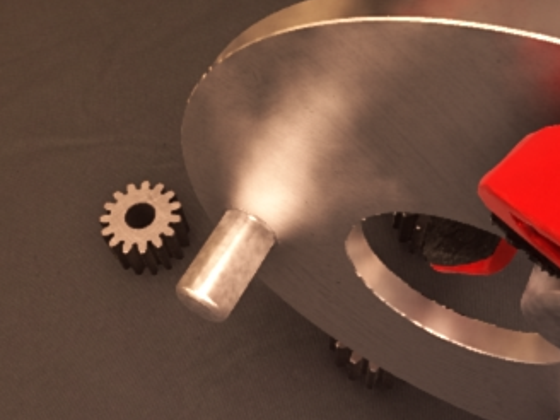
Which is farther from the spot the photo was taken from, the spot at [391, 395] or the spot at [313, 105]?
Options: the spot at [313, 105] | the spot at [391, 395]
the spot at [391, 395]
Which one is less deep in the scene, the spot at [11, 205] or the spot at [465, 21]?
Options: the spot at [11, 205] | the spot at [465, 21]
the spot at [465, 21]
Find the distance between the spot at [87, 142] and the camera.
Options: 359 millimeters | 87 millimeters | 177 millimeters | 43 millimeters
359 millimeters
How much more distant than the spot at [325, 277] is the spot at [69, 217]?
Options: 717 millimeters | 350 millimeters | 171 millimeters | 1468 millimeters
171 millimeters
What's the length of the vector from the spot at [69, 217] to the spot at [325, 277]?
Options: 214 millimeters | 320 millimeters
214 millimeters
